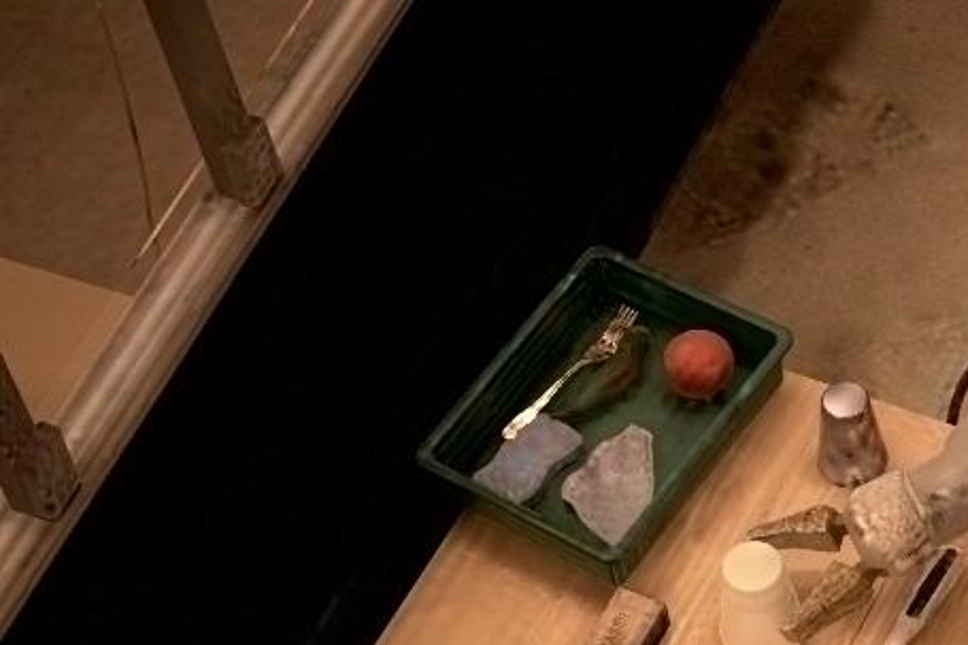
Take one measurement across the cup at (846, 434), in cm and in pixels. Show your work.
Physical size ≈ 6.6 cm
Opposite edges: (819, 444), (878, 424)
Size in pixels = √((878 - 819)² + (444 - 424)²) = 62 px
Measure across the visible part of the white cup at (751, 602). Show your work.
Physical size ≈ 7.5 cm
Opposite edges: (721, 602), (797, 602)
Size in pixels = 797 - 721 = 76 px
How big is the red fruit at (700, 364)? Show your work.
Physical size ≈ 7.4 cm
Opposite edges: (663, 364), (733, 364)
Size in pixels = 733 - 663 = 70 px
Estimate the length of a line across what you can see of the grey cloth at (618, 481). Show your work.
Physical size ≈ 10.8 cm
Opposite edges: (582, 521), (650, 448)
Size in pixels = √((650 - 582)² + (521 - 448)²) = 100 px
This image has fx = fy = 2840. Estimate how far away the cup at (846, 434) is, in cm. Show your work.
Distance = focal length · physical size / size in pixels = 2840 · 6.6 / 62 = 302.3 cm
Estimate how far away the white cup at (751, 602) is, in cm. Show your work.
Distance = focal length · physical size / size in pixels = 2840 · 7.5 / 76 = 280.3 cm
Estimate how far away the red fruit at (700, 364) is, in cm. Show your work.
Distance = focal length · physical size / size in pixels = 2840 · 7.4 / 70 = 300.2 cm
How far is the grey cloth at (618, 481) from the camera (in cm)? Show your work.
Distance = focal length · physical size / size in pixels = 2840 · 10.8 / 100 = 306.7 cm
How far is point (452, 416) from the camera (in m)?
2.95
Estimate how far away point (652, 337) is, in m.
3.08
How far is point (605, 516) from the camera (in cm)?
292.2
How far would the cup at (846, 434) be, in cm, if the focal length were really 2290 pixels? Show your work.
Distance = focal length · physical size / size in pixels = 2290 · 6.6 / 62 = 243.8 cm
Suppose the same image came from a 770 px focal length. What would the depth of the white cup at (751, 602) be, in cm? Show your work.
Distance = focal length · physical size / size in pixels = 770 · 7.5 / 76 = 76.0 cm
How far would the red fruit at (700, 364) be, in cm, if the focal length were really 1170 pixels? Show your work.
Distance = focal length · physical size / size in pixels = 1170 · 7.4 / 70 = 123.7 cm
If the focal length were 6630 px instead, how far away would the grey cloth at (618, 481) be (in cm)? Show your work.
Distance = focal length · physical size / size in pixels = 6630 · 10.8 / 100 = 716.0 cm
